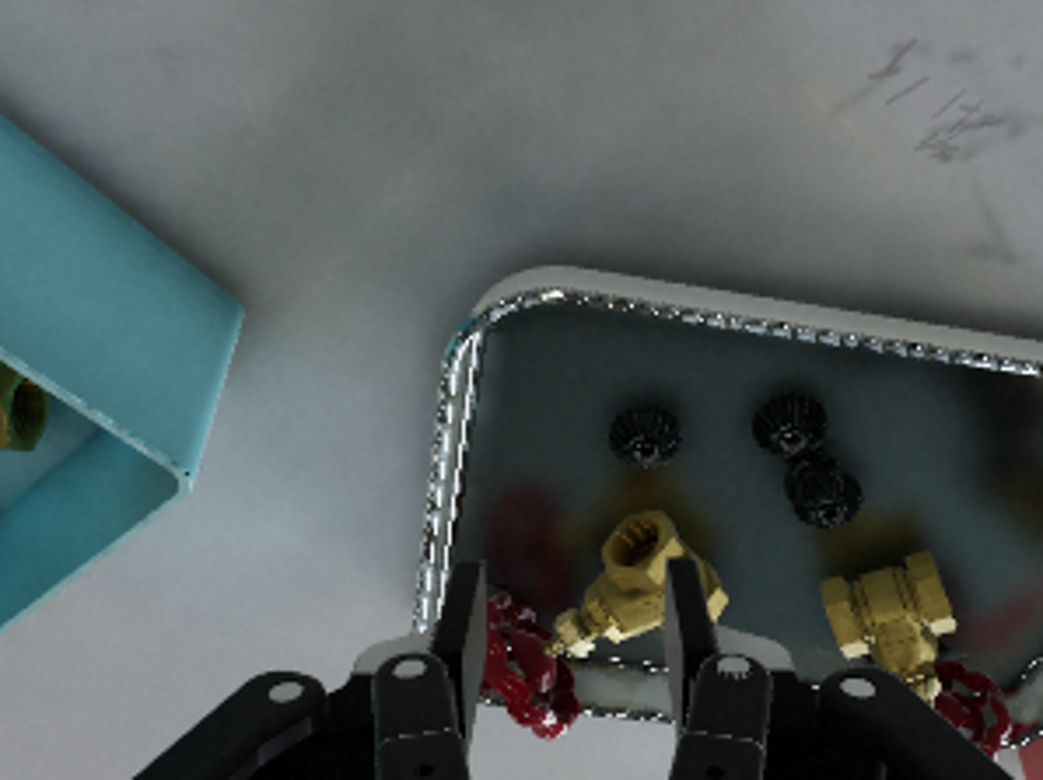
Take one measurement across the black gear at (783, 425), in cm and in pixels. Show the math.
Actual size ≈ 2.0 cm
Endpoints: (752, 432), (825, 418)
Size in the image = √((825 - 752)² + (432 - 418)²) = 74 px
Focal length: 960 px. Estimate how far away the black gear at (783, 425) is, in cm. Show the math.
Depth = focal length × actual size / size in the image = 960 × 2.0 / 74 = 25.9 cm
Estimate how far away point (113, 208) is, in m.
0.232
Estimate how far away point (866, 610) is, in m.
0.303
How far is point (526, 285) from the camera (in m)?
0.234
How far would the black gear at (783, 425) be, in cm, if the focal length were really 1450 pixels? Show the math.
Depth = focal length × actual size / size in the image = 1450 × 2.0 / 74 = 39.2 cm
